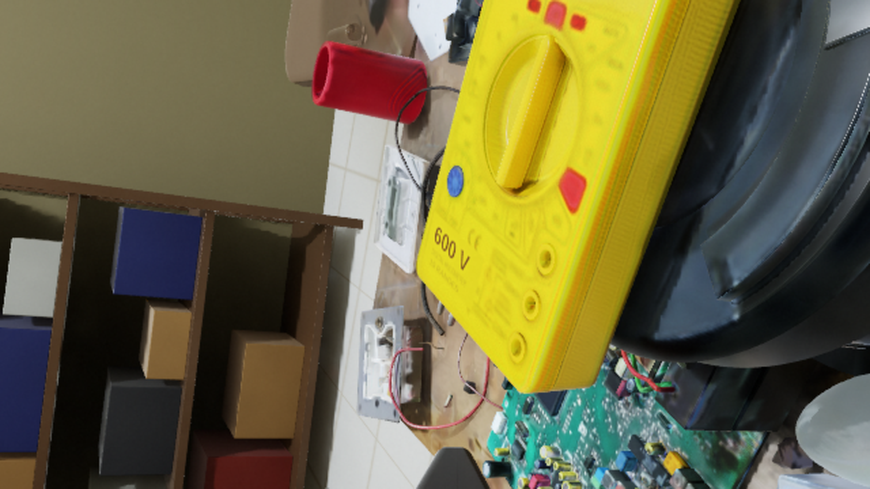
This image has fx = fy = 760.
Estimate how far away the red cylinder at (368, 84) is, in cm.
60.8
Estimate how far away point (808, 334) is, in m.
0.168
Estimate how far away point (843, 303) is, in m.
0.158
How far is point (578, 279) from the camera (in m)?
0.184
